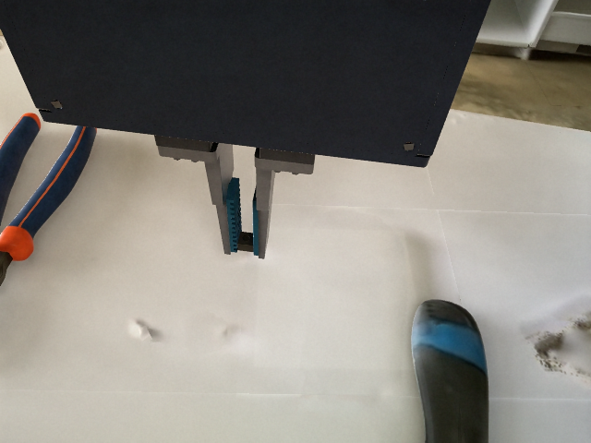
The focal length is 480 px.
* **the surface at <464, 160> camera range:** 39.4 centimetres
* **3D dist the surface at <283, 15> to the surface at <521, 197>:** 28.7 centimetres
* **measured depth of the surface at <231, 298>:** 30.1 centimetres
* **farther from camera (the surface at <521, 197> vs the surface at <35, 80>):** The surface at <521, 197>
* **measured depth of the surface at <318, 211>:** 35.0 centimetres
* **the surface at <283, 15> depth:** 15.0 centimetres
